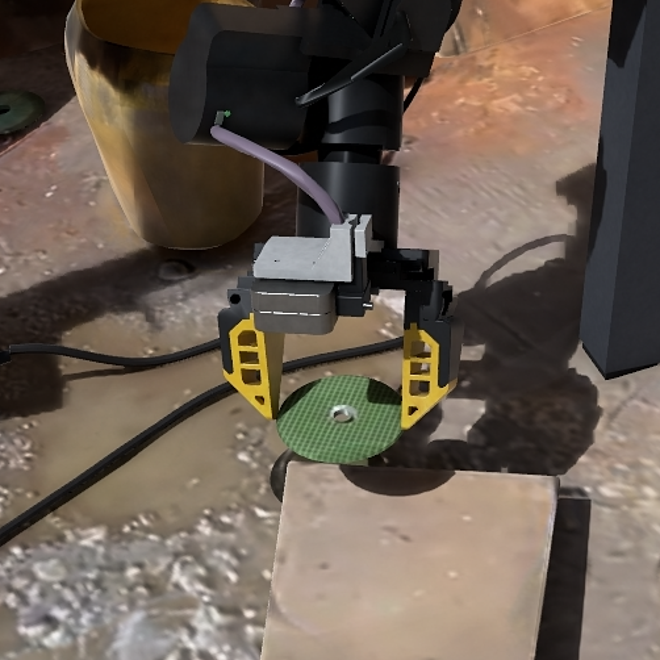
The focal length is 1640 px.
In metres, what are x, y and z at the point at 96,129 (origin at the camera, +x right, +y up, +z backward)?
(-0.167, 0.144, -1.175)

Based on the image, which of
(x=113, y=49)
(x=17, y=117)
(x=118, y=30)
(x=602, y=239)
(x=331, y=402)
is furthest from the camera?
(x=17, y=117)

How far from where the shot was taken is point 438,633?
0.865 meters

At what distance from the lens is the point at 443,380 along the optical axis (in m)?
0.884

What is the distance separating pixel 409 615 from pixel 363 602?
0.026 m

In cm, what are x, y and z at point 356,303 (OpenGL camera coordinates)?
(1.4, 1.4, -82.3)

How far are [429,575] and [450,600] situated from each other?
0.070ft

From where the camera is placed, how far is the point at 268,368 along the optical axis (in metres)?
0.908

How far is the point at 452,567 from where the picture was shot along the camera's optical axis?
0.903m

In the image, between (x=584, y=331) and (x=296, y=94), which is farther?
(x=584, y=331)

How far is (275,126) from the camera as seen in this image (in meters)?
0.862

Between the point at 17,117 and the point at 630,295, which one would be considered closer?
the point at 630,295

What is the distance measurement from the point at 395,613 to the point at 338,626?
31 mm

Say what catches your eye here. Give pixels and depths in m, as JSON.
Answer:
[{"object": "green grinding disc", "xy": [316, 422], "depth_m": 0.917}, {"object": "dark green disc", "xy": [32, 109], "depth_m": 1.409}, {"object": "black cable", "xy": [163, 422], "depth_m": 1.085}]

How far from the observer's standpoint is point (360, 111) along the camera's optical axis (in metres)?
0.877

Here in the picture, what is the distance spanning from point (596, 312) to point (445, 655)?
0.307 meters

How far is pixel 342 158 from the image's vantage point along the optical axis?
0.888 m

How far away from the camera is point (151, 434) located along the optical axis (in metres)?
1.079
